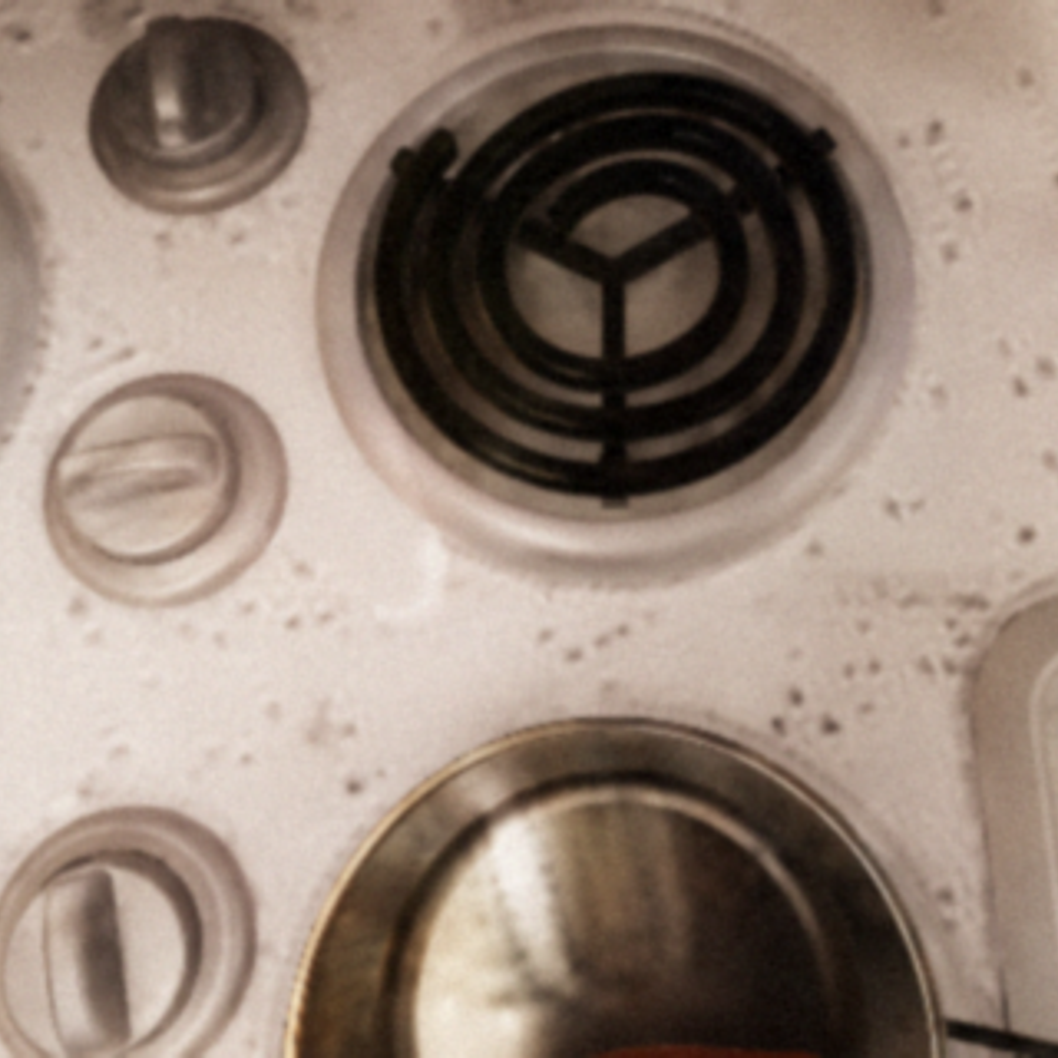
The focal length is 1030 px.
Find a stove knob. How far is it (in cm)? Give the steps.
Position in the image: (57, 980)
Edges: (3, 957), (200, 957)
Span in the image = 200 - 3 = 197 px
Real span: about 3.7 cm
Depth = focal length * real span / span in the image = 1030 * 3.7 / 197 = 19.3 cm
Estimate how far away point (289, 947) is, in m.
0.204
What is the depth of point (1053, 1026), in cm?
19.2
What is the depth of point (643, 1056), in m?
0.159
